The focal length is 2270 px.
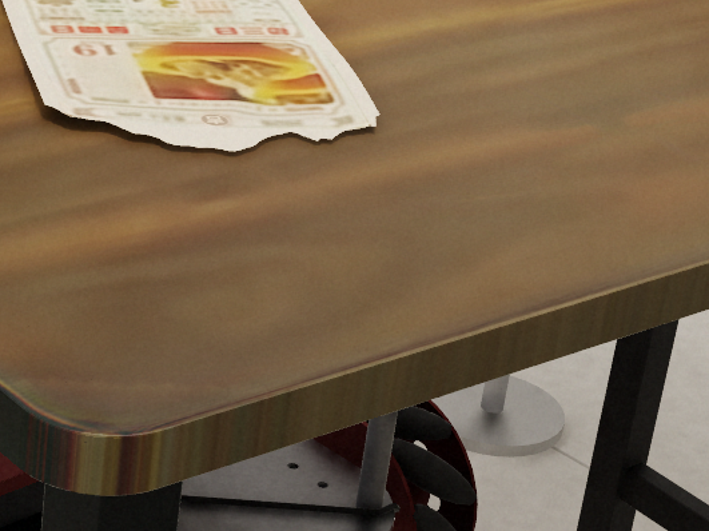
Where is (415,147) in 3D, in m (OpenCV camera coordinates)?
(0.022, -0.043, 0.830)

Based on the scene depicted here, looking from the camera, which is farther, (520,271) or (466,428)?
(466,428)

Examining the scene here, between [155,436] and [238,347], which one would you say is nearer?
[155,436]

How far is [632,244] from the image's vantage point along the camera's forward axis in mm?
779

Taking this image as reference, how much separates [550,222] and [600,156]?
6.7 centimetres

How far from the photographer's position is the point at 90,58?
861mm

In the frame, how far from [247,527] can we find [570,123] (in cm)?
82.0

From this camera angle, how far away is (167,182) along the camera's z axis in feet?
2.54

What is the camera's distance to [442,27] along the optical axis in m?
0.95

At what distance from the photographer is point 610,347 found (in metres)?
2.32

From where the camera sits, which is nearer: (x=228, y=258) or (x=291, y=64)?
(x=228, y=258)

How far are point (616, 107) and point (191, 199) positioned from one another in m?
0.20

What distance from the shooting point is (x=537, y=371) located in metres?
2.26

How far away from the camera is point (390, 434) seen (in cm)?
164.9

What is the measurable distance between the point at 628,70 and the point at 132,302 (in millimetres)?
310

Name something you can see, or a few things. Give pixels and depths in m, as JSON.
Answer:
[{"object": "torn printed paper", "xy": [219, 94], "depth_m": 0.846}]

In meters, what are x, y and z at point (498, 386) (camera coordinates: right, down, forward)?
(0.135, 0.113, 2.133)

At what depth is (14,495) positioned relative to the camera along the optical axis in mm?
1591
